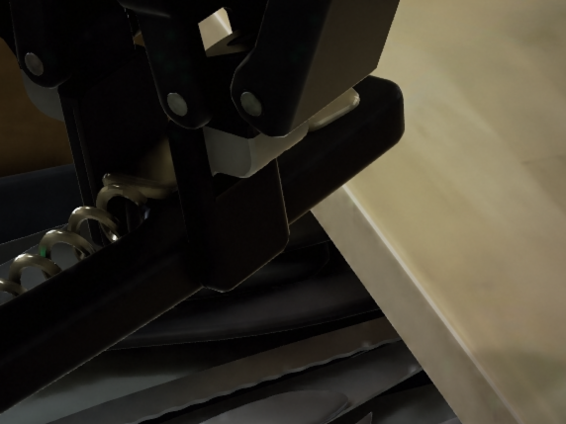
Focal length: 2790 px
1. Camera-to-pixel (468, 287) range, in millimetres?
626 mm
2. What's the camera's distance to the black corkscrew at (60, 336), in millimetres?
509 mm
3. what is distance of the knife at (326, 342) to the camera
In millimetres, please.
922 mm
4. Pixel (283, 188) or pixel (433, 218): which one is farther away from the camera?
pixel (433, 218)
